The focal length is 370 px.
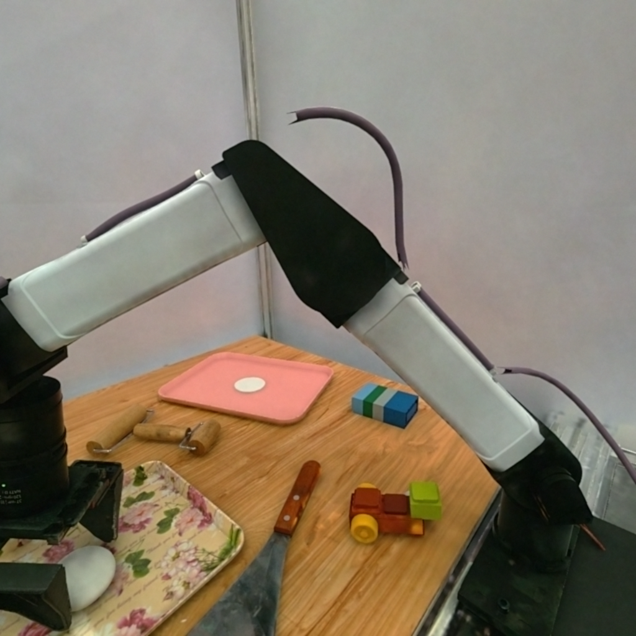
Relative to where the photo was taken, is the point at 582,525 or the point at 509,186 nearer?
the point at 582,525

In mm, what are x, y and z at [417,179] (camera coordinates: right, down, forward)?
(186, -257, 684)

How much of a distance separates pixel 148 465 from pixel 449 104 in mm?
734

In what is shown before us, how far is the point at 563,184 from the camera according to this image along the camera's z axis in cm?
53.5

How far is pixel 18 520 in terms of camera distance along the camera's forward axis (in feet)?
0.991

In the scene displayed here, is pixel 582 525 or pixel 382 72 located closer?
pixel 582 525

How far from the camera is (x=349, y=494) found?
473 millimetres

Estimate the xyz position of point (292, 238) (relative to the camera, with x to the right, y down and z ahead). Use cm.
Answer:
(-1.6, -4.9, 22.8)

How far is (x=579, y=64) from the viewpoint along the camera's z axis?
1.614 ft

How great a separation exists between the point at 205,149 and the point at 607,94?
0.757m

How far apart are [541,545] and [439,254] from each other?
48.0cm

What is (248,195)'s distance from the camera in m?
0.219

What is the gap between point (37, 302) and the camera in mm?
248

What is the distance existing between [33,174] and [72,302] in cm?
56.4

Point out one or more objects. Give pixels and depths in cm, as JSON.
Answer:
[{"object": "pink tray", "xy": [210, 386], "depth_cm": 75.5}, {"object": "red toy car", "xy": [420, 497], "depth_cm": 39.5}, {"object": "wooden rolling pin", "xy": [131, 420], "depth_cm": 60.9}, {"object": "scraper", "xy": [246, 613], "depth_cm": 33.4}]

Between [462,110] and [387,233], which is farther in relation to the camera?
[387,233]

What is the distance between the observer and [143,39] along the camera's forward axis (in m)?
0.730

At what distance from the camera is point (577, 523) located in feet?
1.044
